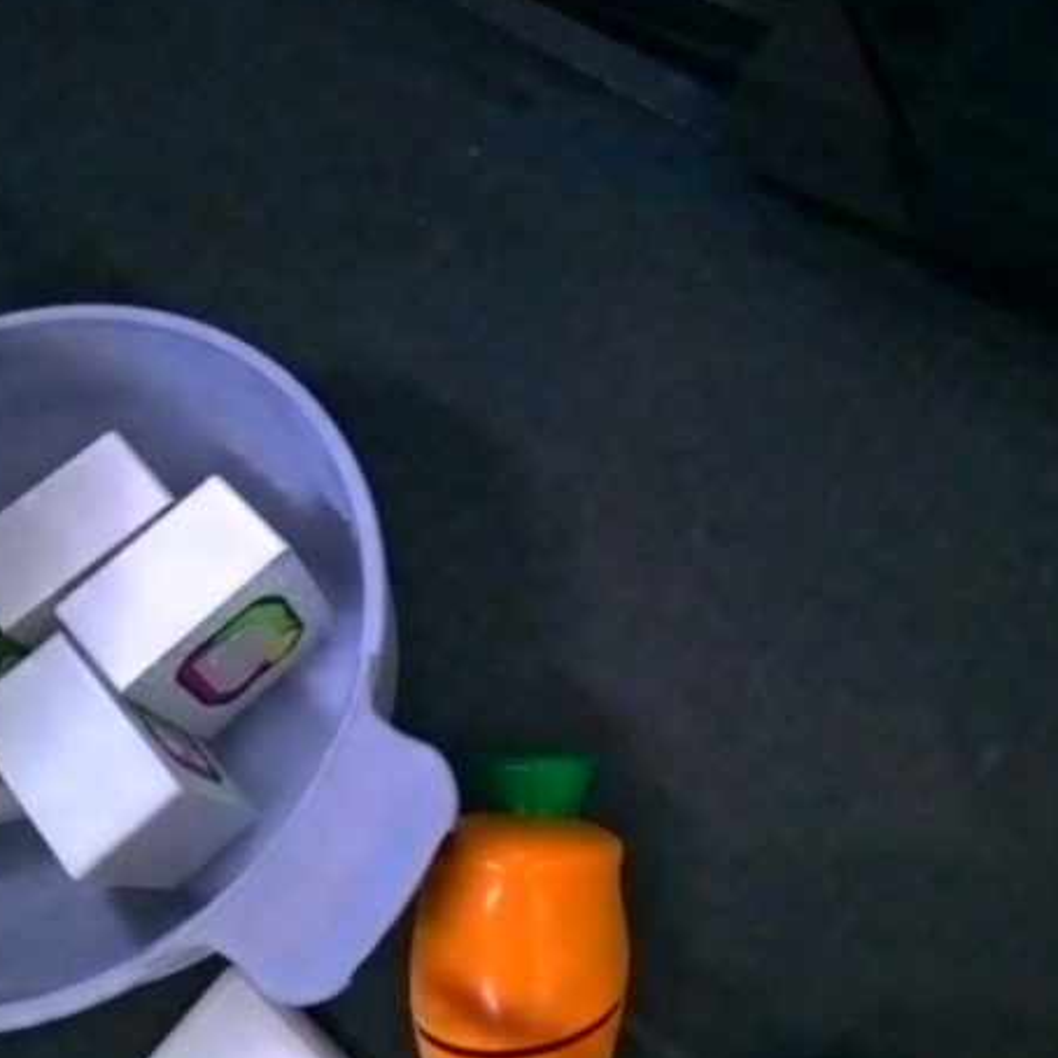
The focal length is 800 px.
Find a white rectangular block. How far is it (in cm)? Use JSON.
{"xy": [168, 791], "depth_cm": 12.4}
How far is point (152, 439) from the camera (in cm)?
17.5
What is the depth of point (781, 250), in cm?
20.2
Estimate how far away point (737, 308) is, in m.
0.196
